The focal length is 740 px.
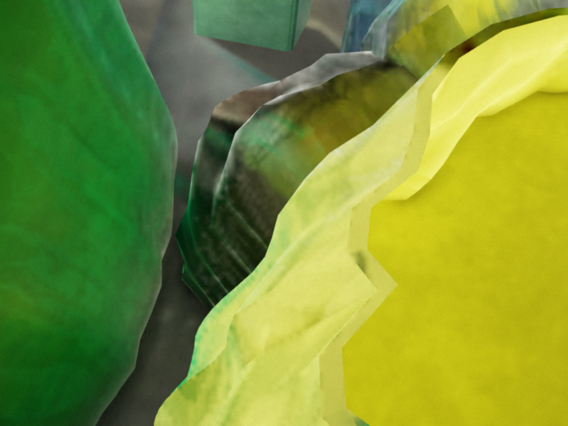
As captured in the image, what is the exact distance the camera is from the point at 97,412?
36.6 cm

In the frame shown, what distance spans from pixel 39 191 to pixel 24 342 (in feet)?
0.199

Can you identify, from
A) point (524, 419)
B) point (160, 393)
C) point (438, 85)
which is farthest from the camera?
point (160, 393)

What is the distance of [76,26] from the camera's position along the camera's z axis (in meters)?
0.251

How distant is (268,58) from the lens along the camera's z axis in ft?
1.779

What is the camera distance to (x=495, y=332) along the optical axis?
282 millimetres

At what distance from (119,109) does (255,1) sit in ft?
0.754

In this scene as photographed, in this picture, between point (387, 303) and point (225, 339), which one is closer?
point (225, 339)

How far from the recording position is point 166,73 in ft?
1.743

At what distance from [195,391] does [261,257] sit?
14.7cm

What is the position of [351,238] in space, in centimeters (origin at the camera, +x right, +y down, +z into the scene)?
(1.3, 0.5, 14.5)

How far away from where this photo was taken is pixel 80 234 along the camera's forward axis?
290 millimetres

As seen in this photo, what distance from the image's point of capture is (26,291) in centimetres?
25.8

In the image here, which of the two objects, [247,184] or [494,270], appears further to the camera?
[247,184]

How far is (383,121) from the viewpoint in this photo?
17.3 centimetres

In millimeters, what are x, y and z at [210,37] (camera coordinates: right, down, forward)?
(-55, -129, 547)

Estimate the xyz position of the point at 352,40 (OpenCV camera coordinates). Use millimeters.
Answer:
(40, -101, 437)

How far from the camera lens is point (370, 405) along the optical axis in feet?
0.870

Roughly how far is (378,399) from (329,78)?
0.543ft

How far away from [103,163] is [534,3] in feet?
0.707

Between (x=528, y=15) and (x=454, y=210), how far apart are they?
0.142 metres

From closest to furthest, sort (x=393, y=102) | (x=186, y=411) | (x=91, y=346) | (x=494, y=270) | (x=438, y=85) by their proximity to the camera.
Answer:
(x=438, y=85)
(x=186, y=411)
(x=494, y=270)
(x=91, y=346)
(x=393, y=102)

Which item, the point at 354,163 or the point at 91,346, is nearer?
the point at 354,163
